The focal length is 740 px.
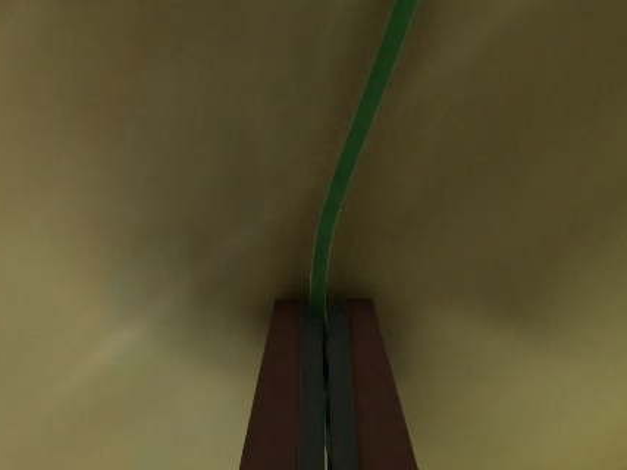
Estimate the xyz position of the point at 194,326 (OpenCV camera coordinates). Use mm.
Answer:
(-19, 15, 119)

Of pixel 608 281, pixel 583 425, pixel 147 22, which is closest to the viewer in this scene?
pixel 147 22

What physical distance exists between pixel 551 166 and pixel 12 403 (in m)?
0.10

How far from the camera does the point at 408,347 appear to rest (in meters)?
0.12

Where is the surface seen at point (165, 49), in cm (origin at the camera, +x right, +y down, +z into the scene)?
(-1.8, -2.3, 9.0)

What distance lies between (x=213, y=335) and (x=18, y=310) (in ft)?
0.10

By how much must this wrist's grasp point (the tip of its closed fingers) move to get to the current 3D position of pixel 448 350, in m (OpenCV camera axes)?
(0.021, -0.001, 0.005)

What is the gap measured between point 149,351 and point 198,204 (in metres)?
0.03

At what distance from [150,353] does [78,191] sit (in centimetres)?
3.3

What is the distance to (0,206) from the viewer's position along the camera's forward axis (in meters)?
0.10

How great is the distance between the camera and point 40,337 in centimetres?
12.0

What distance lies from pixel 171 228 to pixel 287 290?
2.0 centimetres

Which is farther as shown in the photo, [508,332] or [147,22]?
[508,332]

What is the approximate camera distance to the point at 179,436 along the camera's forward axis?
13.6 centimetres

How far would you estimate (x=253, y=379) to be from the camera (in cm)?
12.7

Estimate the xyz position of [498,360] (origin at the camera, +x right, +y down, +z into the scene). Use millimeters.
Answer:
(31, 21, 124)

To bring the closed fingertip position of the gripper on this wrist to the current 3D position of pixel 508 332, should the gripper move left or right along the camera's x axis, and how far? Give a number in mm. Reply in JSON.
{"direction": "right", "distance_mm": 30}

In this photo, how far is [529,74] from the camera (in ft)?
0.30

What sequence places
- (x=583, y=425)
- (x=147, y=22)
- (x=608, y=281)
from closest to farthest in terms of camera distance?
(x=147, y=22) < (x=608, y=281) < (x=583, y=425)

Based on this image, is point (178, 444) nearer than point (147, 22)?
No

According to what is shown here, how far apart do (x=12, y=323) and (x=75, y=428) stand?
0.03 meters

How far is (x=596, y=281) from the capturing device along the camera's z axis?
11.4cm

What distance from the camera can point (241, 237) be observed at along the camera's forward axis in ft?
0.35

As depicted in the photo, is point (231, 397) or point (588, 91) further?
point (231, 397)

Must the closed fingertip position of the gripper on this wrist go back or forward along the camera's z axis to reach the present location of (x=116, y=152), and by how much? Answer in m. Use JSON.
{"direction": "back", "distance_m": 0.019}

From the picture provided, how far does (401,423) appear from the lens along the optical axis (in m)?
0.09

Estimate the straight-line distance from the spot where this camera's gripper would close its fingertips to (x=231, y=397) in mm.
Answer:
22
